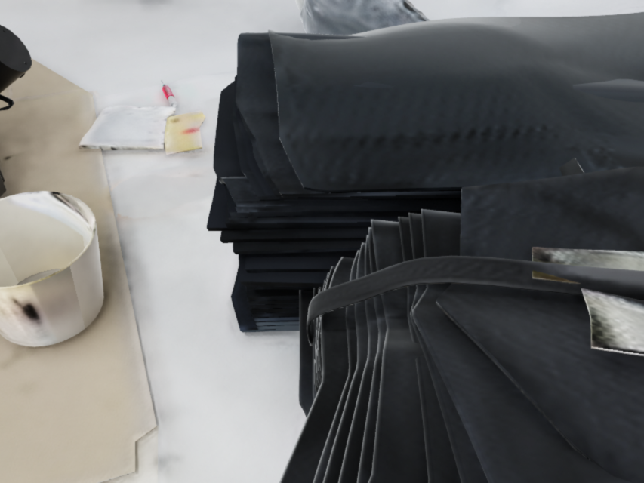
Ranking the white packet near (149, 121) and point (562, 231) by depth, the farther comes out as the white packet near (149, 121).
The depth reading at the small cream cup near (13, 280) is 55.4 cm.
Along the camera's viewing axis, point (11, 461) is 44.1 cm out.
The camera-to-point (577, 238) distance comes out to 36.8 cm.
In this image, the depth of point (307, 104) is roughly 46.0 cm.
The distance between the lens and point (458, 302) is 32.4 cm.
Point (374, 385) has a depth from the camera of 29.6 cm.
